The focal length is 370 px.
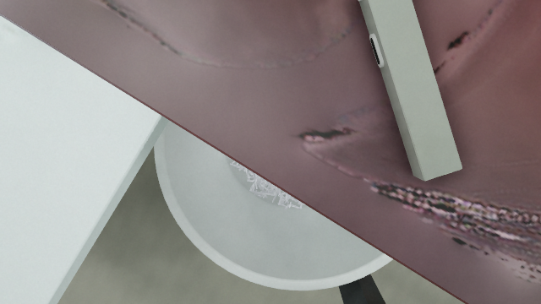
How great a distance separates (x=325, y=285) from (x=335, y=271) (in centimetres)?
2.7

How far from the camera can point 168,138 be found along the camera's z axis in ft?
1.845

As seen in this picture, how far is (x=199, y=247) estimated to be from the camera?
0.561 m

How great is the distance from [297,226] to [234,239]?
0.188 m

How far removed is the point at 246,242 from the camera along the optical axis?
0.646m

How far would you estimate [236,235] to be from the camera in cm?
65.1

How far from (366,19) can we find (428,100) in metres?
0.039

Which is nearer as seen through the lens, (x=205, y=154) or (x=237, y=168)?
(x=205, y=154)

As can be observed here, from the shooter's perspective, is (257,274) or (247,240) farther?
(247,240)

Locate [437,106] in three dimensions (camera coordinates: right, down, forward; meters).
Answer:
(0.061, -0.016, 0.136)

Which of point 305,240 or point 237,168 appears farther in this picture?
point 237,168

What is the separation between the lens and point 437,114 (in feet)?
0.448

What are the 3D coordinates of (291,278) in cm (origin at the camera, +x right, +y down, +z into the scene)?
(3.1, 19.1, 56.5)

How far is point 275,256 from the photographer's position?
633 millimetres

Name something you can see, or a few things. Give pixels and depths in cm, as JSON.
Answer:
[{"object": "grey bar", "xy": [411, 62], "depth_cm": 13.5}]

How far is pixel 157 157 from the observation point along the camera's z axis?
55.1 centimetres

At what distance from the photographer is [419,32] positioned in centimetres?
13.4
